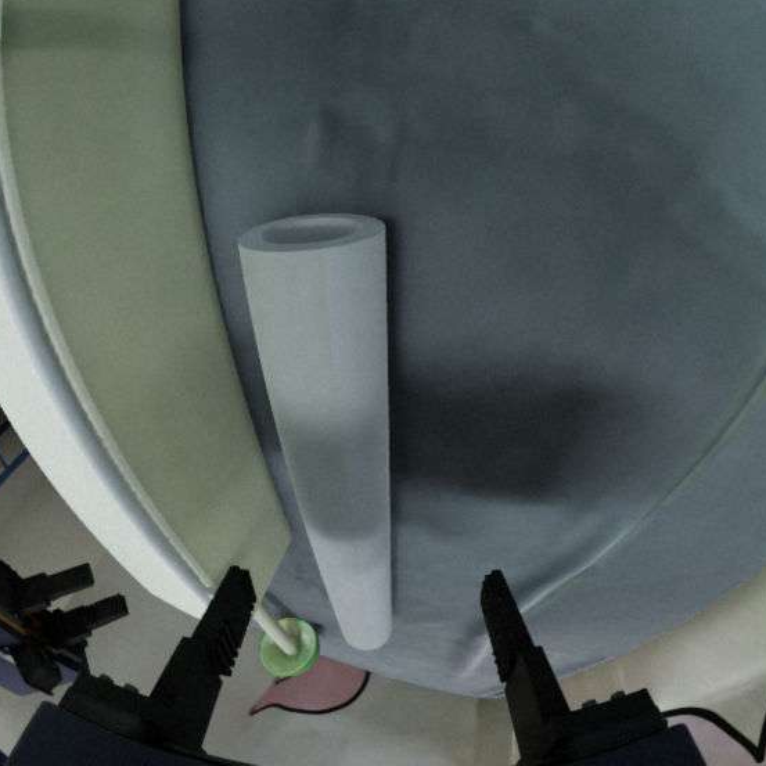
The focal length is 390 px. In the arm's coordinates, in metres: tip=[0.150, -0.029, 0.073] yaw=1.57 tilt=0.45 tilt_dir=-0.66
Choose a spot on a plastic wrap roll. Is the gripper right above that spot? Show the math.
Plastic wrap roll: at (341, 477)
Where the gripper would land: (408, 465)
Error right in the image: about -0.015 m
Error up in the image: about 0.031 m (measured parallel to the ground, though from here the point appears below the landing spot)
Image right, in the arm's axes = (cos(yaw), sin(yaw)) = (cos(1.57), sin(1.57)) = (0.001, 1.000)
Image up, in the arm's axes = (-sin(yaw), cos(yaw)) = (-1.000, 0.001)
Move = error right * image right + error up * image up = -0.015 * (0.001, 1.000) + 0.031 * (-1.000, 0.001) = (-0.031, -0.015) m
Target = tip + move = (0.150, -0.029) + (-0.031, -0.015) = (0.119, -0.044) m
Distance to move = sqrt((-0.031)^2 + (-0.015)^2) = 0.034 m
Lined up (within 0.02 m)? 0.034 >= 0.02, so no
